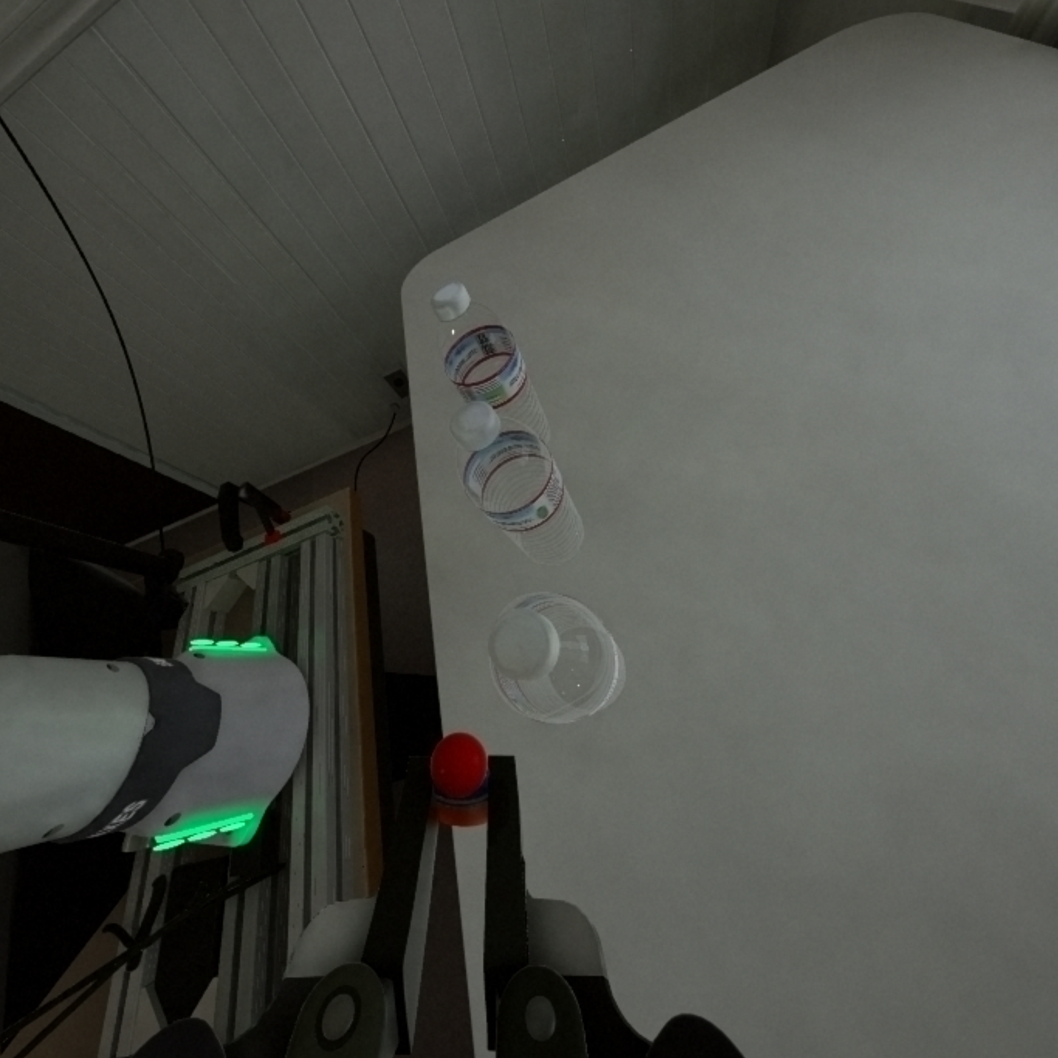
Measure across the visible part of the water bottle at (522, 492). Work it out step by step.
Actual size ~ 6.1 cm
Opposite edges: (483, 513), (560, 474)
Apparent size = sqrt((560 - 483)**2 + (513 - 474)**2) = 86 px
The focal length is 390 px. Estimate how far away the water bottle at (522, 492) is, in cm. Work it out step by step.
Distance = focal length * actual size / apparent size = 390 * 6.1 / 86 = 27.7 cm
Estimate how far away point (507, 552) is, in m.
0.392
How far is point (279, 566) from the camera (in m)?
0.500
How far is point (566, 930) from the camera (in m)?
0.066
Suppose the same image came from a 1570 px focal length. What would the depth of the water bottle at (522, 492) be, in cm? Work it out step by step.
Distance = focal length * actual size / apparent size = 1570 * 6.1 / 86 = 111.4 cm
